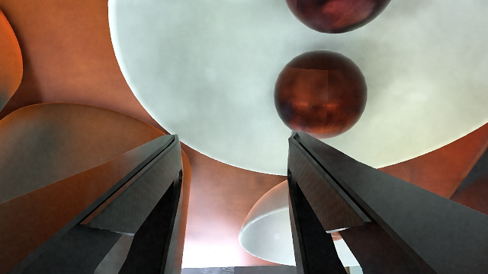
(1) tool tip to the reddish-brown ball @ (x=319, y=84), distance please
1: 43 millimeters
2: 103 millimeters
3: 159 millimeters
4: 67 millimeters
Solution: 4
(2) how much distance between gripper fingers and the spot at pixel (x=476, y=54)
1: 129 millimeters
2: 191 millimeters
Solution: 1
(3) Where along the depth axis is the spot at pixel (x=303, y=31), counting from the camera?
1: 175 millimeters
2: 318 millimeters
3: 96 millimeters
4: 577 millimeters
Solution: 1
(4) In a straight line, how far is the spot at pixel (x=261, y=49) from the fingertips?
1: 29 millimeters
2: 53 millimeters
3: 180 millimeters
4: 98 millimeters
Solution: 4
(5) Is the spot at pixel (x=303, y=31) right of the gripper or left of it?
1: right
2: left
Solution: 1
